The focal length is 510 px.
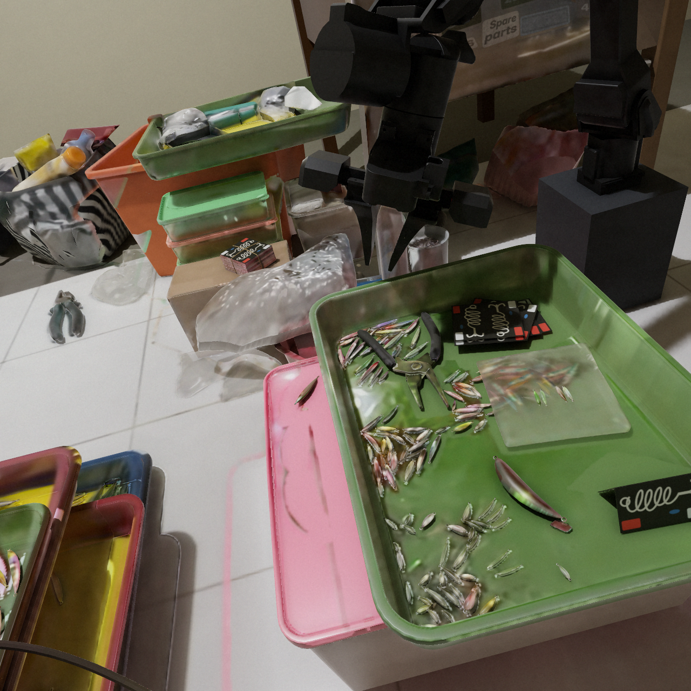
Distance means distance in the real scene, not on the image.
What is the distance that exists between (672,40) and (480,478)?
0.832m

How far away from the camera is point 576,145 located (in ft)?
3.011

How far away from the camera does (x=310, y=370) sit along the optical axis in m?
0.551

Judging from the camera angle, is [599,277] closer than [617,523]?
No

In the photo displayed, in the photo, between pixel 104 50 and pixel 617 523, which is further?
pixel 104 50

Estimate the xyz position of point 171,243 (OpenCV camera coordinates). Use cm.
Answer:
(-30.5, -17.8, 89.8)

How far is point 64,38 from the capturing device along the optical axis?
157.7cm

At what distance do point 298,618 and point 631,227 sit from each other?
26.03 inches

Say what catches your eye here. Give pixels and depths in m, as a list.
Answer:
- large curved lure (513, 485): 0.384 m
- clear plastic pouch (502, 389): 0.457 m
- crumpled grey bag (187, 124): 0.972 m

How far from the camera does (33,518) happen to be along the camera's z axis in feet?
1.741

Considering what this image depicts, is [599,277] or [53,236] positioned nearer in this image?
[599,277]

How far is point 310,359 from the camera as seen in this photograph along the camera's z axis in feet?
1.837

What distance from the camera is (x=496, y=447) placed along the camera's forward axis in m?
0.426

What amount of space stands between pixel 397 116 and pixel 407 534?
1.154ft

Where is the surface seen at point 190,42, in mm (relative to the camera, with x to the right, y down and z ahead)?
(-499, -979, 1653)

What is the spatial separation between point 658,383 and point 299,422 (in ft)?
1.020

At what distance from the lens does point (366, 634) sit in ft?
1.219

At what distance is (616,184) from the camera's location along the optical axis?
0.712 metres
